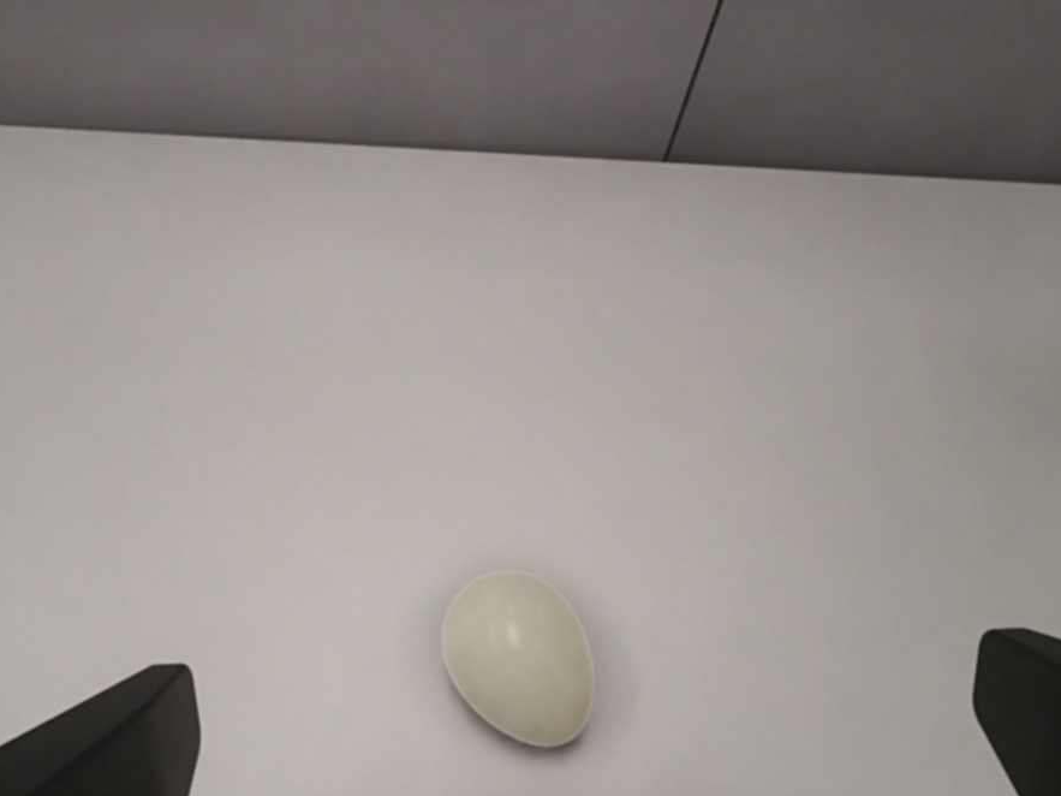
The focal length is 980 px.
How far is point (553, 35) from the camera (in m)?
0.401
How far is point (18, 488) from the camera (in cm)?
37.9
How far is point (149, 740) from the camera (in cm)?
9.3
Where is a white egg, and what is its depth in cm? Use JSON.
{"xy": [518, 658], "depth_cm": 31.3}
